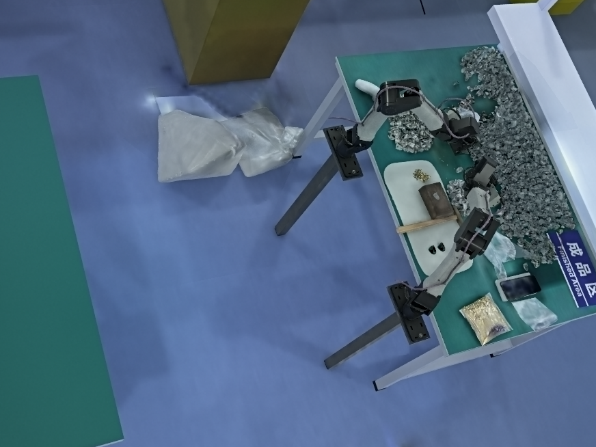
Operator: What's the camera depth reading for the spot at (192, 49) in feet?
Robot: 11.6ft
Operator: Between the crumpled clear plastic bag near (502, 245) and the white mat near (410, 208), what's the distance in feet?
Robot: 1.2ft
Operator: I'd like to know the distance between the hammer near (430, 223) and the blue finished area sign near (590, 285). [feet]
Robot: 2.3ft
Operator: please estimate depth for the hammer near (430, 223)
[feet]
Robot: 9.3ft
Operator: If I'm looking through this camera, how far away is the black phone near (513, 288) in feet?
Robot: 9.3ft
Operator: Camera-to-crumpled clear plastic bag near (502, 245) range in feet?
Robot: 9.6ft
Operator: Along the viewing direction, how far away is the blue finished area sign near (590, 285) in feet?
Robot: 9.8ft
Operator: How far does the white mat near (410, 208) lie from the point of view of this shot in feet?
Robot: 9.4ft
